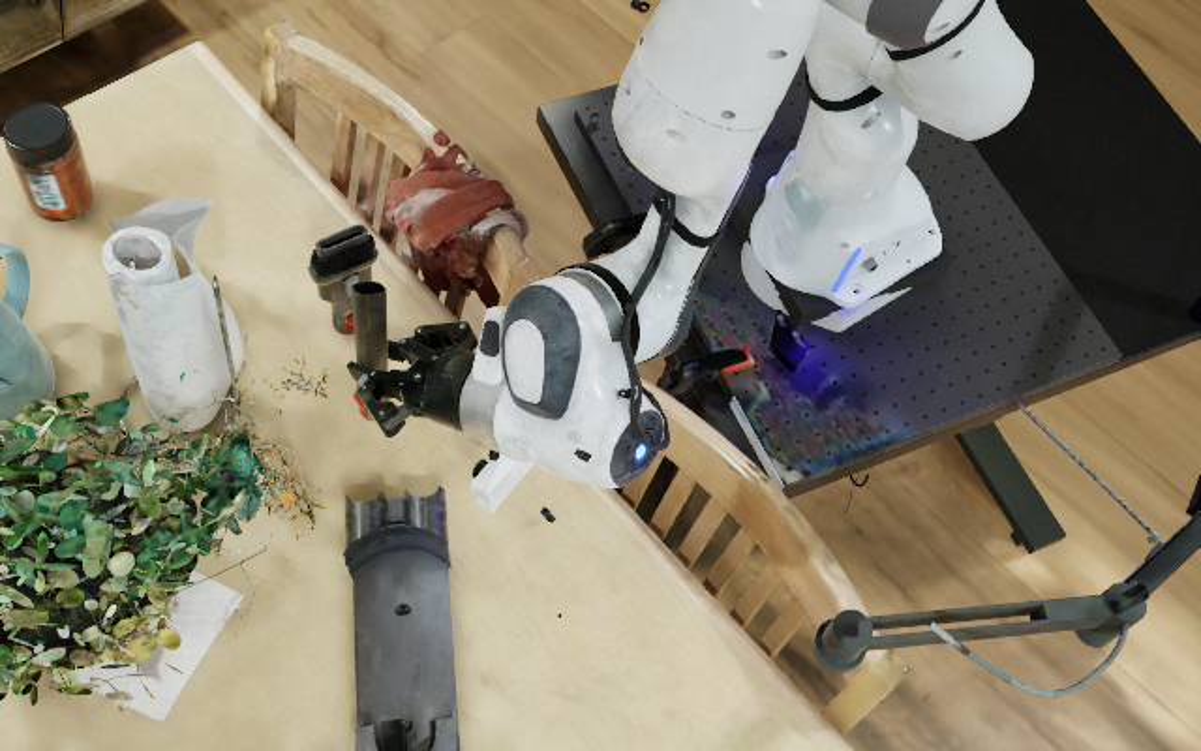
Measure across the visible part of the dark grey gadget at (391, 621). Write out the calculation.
Real size ≈ 9.6 cm
Endpoints: (354, 624), (452, 618)
Apparent size = √((452 - 354)² + (624 - 618)²) = 98 px
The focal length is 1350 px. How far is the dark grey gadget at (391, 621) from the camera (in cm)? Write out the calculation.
Depth = focal length · real size / apparent size = 1350 · 9.6 / 98 = 132.2 cm
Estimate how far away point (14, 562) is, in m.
1.185
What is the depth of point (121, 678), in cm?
129.5
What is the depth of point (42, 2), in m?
2.515
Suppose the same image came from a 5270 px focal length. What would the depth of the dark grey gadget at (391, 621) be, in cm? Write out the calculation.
Depth = focal length · real size / apparent size = 5270 · 9.6 / 98 = 516.2 cm
